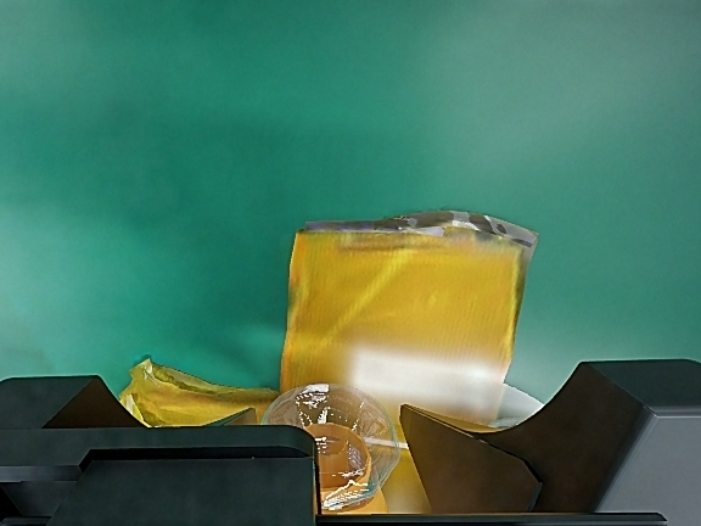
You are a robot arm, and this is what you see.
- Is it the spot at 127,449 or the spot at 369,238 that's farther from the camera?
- Ranking the spot at 127,449 and the spot at 369,238 by depth, the farther comes out as the spot at 369,238.
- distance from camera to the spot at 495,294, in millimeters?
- From the lens, the spot at 495,294 is about 164 mm away.
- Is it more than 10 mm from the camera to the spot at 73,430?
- Yes
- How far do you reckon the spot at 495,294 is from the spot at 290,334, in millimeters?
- The spot at 495,294 and the spot at 290,334 are 116 mm apart.
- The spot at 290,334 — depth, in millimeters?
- Looking through the camera, the spot at 290,334 is about 161 mm away.
